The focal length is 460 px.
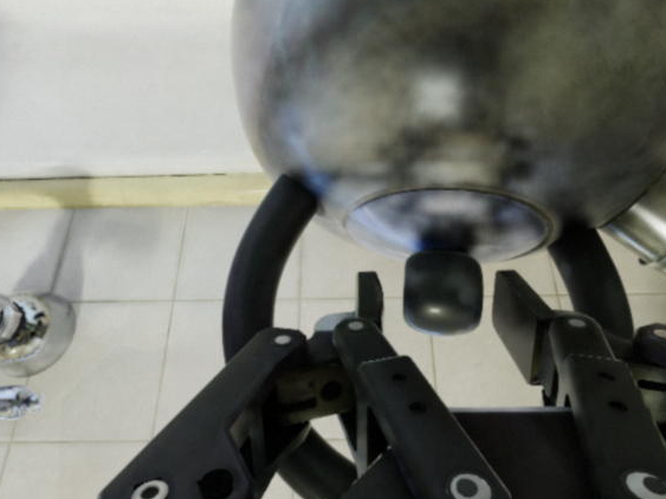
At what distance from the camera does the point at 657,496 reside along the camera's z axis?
6.4 centimetres

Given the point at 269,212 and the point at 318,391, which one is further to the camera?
the point at 269,212

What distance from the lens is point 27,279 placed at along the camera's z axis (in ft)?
1.382

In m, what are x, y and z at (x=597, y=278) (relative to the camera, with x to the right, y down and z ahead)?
(0.095, 0.010, 0.163)

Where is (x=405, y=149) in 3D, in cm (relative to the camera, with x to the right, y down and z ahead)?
(2.1, -2.9, 13.2)

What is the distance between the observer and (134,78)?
44.4 cm

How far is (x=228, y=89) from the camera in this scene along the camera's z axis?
43.7 cm

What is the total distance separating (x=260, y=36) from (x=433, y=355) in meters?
0.294

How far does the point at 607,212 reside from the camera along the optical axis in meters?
0.158

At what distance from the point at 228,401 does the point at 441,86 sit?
9.1 cm

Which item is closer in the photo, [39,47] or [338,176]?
[338,176]

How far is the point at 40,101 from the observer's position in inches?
17.59

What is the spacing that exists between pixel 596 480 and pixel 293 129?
120 millimetres

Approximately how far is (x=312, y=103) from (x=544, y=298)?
32.2 centimetres

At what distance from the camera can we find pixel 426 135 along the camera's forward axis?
0.127m

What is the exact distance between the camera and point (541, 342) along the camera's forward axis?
12.8 centimetres

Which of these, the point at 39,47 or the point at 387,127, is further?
the point at 39,47
